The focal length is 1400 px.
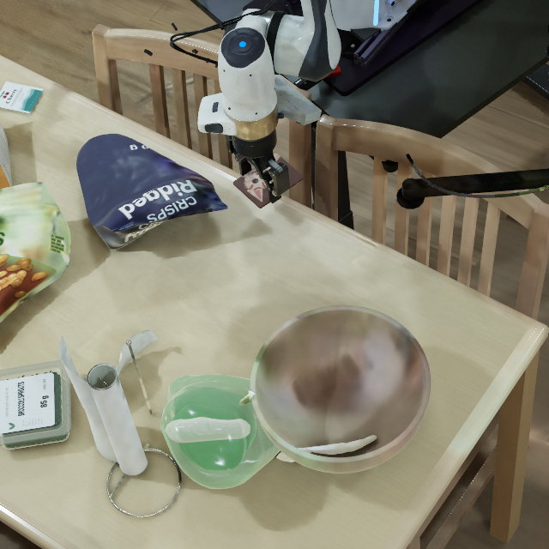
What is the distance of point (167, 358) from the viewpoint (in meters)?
2.35

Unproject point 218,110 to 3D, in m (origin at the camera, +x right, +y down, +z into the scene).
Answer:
(-0.092, -0.268, 2.291)

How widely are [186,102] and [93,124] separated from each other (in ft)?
0.64

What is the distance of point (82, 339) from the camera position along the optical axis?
239.1 cm

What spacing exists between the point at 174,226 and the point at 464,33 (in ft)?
2.19

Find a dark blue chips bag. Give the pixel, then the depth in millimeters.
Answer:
(140, 184), 2473 millimeters

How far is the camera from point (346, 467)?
2.09 metres

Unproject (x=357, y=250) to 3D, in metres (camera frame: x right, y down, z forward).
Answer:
(0.144, -0.041, 2.440)

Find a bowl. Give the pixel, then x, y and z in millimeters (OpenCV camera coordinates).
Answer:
[334, 379], at (97, 171, 2281)

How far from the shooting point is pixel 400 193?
7.400 ft

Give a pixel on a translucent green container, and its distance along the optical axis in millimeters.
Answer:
(200,443), 2078 millimeters

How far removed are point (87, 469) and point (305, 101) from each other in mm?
701

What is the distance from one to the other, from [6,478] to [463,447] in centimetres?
73.2

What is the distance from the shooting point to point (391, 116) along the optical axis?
2.56 meters

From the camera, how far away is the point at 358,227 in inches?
133.69

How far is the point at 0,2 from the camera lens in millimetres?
3953

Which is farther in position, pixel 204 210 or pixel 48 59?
pixel 48 59

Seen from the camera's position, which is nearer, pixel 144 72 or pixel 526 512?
pixel 526 512

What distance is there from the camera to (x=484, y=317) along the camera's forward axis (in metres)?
2.34

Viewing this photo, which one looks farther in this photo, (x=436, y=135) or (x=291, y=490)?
(x=436, y=135)
